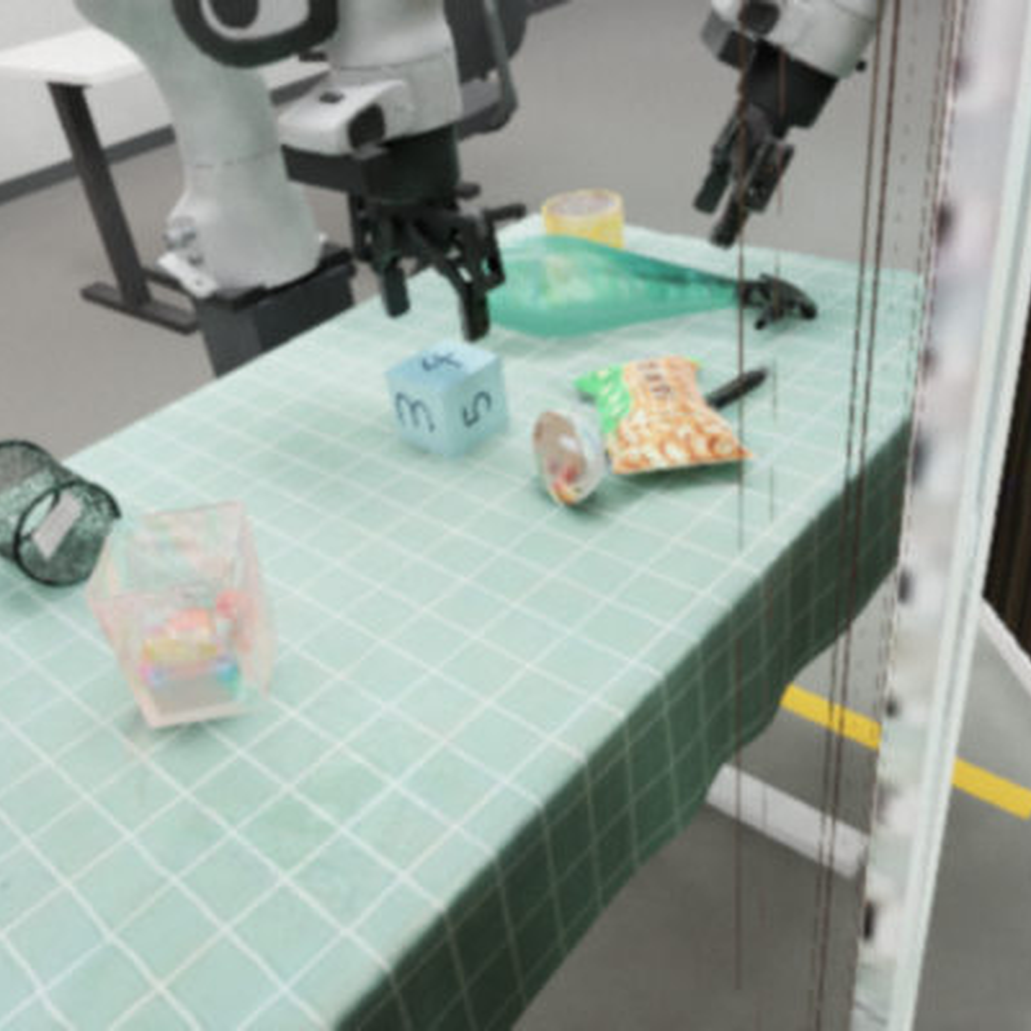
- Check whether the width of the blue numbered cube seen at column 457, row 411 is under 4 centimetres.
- No
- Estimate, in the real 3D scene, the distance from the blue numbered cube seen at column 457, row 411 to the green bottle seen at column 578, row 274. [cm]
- About 21 centimetres.
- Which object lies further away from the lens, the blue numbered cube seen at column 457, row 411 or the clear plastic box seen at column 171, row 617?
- The blue numbered cube is the farther one.
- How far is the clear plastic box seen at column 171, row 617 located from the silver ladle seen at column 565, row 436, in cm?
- I get 33 centimetres.
